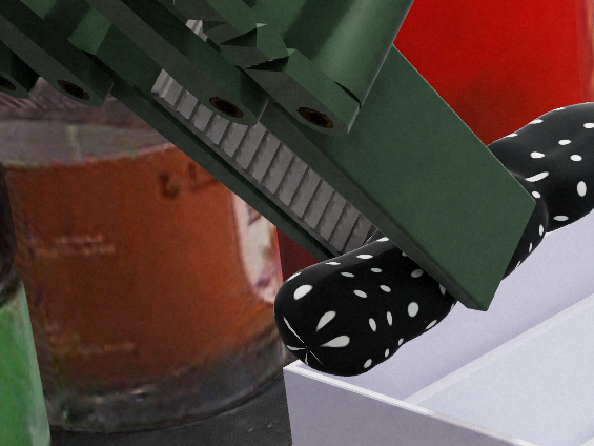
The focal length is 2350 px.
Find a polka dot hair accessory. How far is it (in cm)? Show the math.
Location: (362, 284)
Edges: (327, 259), (393, 354)
Size in the image = √((393 − 327)² + (354 − 259)²) = 116 px
Actual size ≈ 2.1 cm
Distance from the camera = focal length × actual size / size in the image = 2350 × 2.1 / 116 = 42.5 cm
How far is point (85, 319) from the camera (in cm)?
60.1
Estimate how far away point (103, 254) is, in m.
0.593
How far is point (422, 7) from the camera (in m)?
0.620
